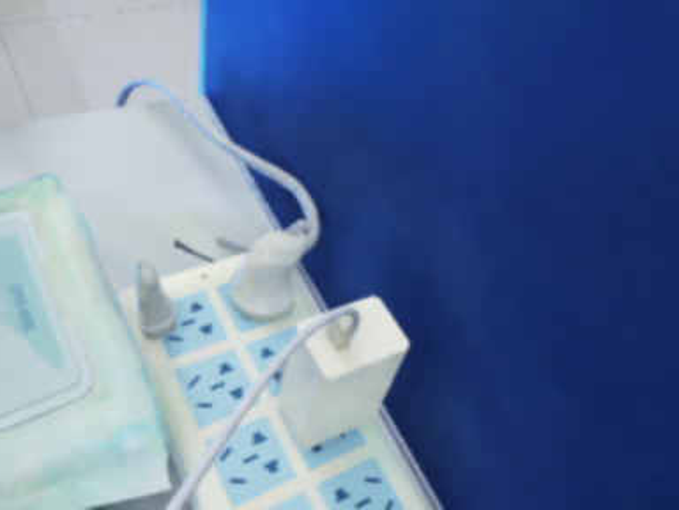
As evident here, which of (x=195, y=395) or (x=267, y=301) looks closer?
(x=195, y=395)

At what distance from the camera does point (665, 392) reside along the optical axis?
0.633 ft

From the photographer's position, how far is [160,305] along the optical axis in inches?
12.94

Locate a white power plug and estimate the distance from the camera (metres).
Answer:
(259, 275), 0.348 metres

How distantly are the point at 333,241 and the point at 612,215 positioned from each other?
7.87 inches

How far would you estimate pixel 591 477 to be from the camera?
23.0 centimetres

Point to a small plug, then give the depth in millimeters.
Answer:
(149, 289), 313 millimeters

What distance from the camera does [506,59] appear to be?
0.713 ft

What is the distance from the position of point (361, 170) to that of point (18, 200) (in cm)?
18.8

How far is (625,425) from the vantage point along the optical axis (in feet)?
0.690

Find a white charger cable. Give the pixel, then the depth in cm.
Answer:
(354,312), 24.1 cm

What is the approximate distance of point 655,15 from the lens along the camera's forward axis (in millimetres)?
167

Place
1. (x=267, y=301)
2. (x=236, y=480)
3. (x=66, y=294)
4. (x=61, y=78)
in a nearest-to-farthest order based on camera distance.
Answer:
(x=236, y=480), (x=66, y=294), (x=267, y=301), (x=61, y=78)

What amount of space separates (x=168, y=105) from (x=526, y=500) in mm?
391

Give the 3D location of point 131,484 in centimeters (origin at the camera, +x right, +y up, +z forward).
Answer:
(-9.0, -10.0, 28.4)

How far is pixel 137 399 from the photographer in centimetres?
29.5

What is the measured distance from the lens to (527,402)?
0.252m

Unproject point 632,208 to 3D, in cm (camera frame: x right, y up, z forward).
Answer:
(8.4, 1.3, 18.8)

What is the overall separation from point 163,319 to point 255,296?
0.162 feet

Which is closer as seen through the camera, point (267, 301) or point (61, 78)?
point (267, 301)
